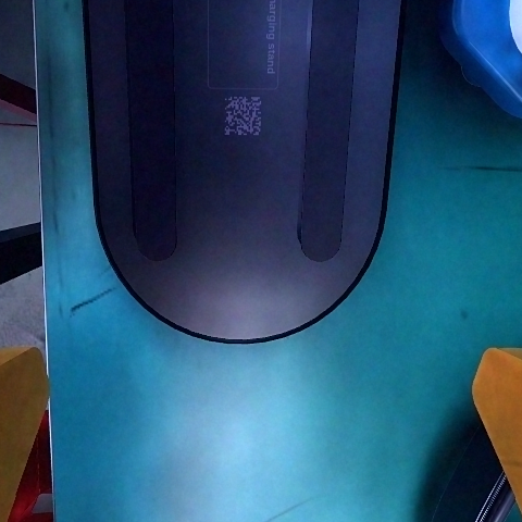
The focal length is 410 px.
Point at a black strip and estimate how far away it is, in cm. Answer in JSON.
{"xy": [153, 196], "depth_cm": 12.4}
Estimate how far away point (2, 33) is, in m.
0.830
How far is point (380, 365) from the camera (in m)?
0.176
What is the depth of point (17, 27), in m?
0.827
